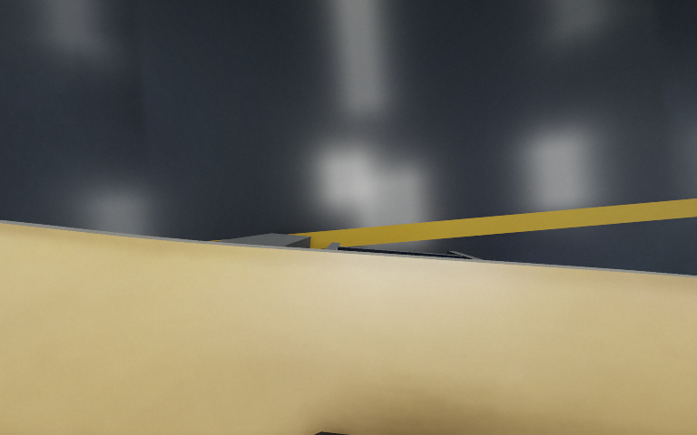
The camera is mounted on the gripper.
- I'd like to know the distance between the spot at pixel [406, 134] and the spot at pixel [475, 172]. In m, please.
- roughly 0.27 metres
- Say the depth of the spot at pixel [423, 219]. In m, please.
- roughly 1.24 metres
- Check if the spot at pixel [406, 134] is closer to camera than the spot at pixel [250, 266].
- no
- the depth at the spot at pixel [394, 170] in m?
- roughly 1.24 metres
